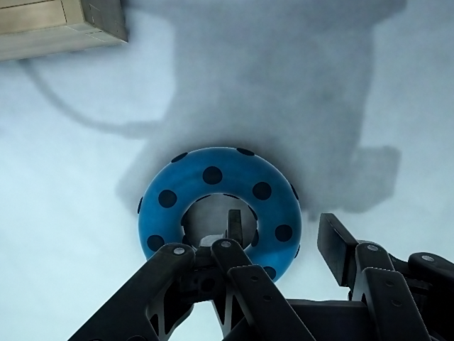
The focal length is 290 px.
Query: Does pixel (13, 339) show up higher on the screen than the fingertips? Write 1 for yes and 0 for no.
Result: 0.
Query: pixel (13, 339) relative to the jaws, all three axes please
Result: 18.7 cm to the left, 10.4 cm down, 1.8 cm forward.
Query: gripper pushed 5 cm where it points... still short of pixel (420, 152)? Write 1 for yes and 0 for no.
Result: 0
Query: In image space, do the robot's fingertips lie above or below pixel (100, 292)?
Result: Above.
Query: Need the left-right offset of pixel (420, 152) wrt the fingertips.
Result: 8.8 cm to the right.
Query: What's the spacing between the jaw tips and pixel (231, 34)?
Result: 10.8 cm.
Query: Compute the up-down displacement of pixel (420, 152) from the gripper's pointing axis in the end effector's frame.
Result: 3.6 cm up.
